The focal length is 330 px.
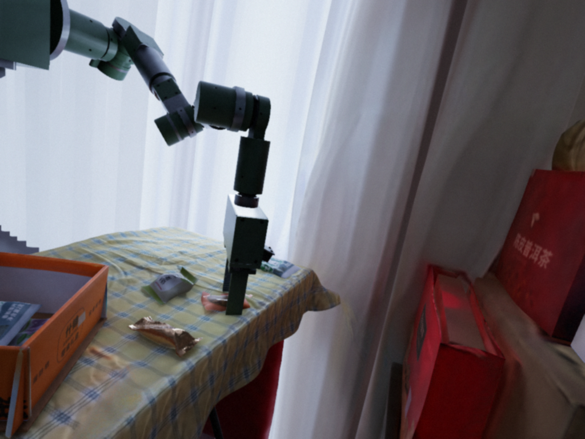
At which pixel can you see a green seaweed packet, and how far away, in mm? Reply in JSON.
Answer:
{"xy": [284, 269], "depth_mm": 701}

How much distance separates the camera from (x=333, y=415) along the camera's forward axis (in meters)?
0.83

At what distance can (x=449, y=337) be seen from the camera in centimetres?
43.9

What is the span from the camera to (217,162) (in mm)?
1140

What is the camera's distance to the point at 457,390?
1.391 feet

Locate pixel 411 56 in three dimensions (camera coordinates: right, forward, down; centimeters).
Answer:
(23.7, 67.0, -32.5)

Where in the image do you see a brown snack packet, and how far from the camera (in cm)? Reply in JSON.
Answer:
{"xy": [182, 340], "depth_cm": 40.7}

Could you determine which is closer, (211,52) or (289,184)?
(289,184)

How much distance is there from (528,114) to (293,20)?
0.66 meters

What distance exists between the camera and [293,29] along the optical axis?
3.078ft

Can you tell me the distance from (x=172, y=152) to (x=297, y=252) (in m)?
0.77

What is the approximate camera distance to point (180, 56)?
4.009 feet

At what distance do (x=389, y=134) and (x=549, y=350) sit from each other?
464 millimetres

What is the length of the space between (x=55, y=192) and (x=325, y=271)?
5.494 ft

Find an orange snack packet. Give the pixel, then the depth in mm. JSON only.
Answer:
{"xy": [210, 302], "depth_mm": 516}

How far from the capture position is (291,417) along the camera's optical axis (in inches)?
35.82

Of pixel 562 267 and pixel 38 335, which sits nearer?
pixel 38 335

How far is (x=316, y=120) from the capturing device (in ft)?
2.62

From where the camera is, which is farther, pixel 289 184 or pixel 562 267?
pixel 289 184

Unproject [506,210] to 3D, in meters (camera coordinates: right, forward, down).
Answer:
(0.400, 0.626, -0.017)

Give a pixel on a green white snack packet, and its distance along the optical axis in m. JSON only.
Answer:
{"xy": [183, 280], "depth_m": 0.545}
